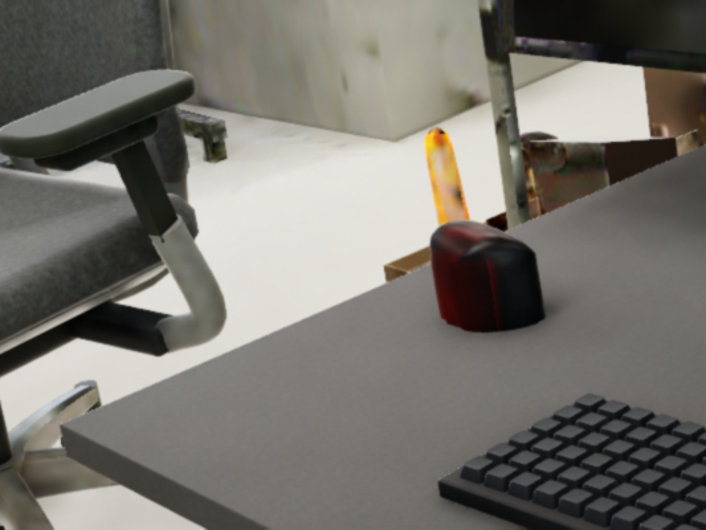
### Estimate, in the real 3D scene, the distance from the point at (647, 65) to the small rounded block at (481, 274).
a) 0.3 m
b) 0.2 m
b) 0.2 m

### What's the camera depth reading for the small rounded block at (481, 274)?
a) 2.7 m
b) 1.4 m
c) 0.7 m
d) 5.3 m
b) 1.4 m

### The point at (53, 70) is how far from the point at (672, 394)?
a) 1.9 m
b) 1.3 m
b) 1.3 m

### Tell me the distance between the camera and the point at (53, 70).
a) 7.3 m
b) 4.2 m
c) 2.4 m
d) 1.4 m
c) 2.4 m

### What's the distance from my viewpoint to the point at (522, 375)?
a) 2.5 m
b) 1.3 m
b) 1.3 m

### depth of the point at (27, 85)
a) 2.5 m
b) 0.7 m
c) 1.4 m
a) 2.5 m

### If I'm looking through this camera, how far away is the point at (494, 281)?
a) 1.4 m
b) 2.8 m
a) 1.4 m

